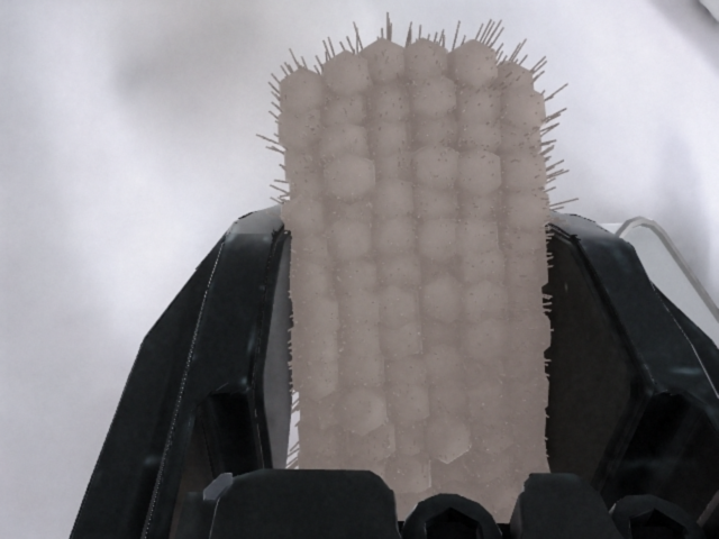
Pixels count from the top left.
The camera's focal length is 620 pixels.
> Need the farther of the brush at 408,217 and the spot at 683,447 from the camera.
The brush at 408,217
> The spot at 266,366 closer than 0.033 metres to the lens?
No
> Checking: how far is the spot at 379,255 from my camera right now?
About 0.086 metres
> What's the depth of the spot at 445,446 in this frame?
About 0.084 metres
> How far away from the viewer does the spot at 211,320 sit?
About 0.065 metres
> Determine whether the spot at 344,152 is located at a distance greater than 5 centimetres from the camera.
Yes
